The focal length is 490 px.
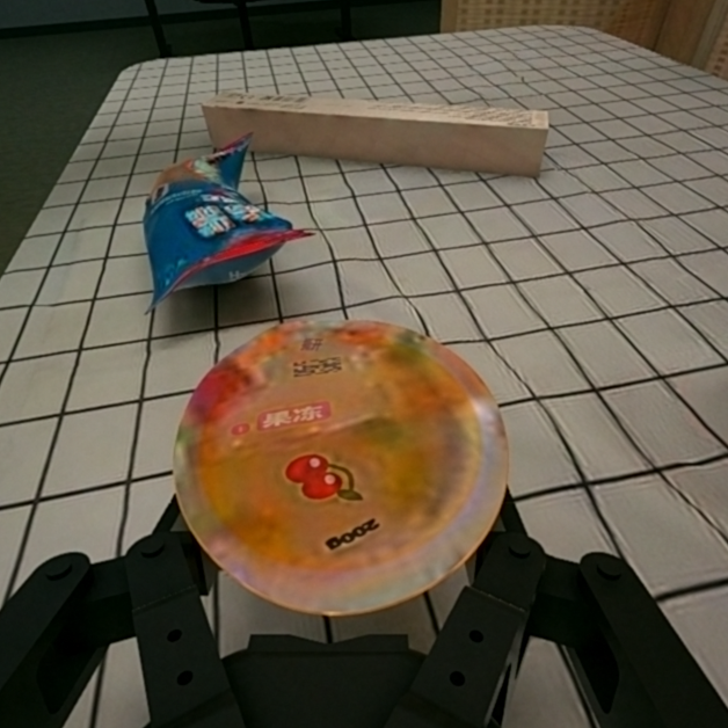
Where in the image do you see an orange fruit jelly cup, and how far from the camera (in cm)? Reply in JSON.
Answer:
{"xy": [268, 450], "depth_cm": 12.7}

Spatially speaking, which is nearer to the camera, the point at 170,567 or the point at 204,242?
the point at 170,567

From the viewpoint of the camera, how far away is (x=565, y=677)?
15.7 centimetres

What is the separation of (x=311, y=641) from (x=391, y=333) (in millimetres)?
91

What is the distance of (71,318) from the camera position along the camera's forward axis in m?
0.302

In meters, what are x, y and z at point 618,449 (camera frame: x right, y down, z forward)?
(0.114, 0.038, 0.216)

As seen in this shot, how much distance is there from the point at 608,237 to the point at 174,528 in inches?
13.18

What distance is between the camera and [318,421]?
133 millimetres

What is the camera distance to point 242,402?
13.9 cm

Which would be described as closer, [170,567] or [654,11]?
[170,567]

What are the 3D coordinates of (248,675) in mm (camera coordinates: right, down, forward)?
(-21, 56, 89)

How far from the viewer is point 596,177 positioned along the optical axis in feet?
1.329

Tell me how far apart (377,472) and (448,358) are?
46mm

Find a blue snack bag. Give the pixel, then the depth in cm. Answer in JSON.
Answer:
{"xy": [220, 228], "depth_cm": 27.4}

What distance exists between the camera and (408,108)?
425 mm

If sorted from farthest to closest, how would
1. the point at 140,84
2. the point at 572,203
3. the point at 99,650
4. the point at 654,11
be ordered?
the point at 654,11, the point at 140,84, the point at 572,203, the point at 99,650

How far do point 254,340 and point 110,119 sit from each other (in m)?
0.550

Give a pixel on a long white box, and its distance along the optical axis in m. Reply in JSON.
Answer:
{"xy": [352, 122], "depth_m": 0.423}

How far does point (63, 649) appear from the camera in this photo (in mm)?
111

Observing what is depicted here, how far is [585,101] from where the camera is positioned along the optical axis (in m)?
0.540
